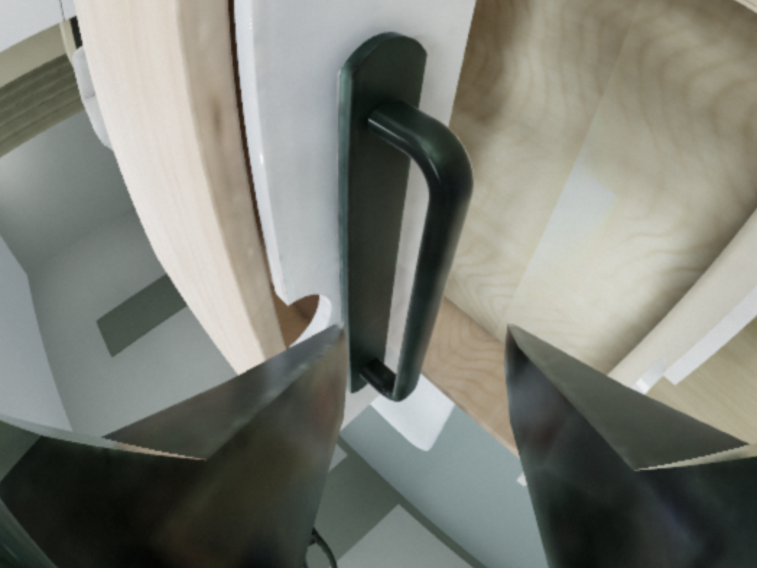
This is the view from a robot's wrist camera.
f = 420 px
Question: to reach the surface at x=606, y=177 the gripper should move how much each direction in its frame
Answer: Right 9.3 cm, up 2.6 cm, forward 12.8 cm

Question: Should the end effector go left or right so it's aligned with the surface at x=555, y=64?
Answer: Right

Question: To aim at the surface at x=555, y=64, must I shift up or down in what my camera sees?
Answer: Up

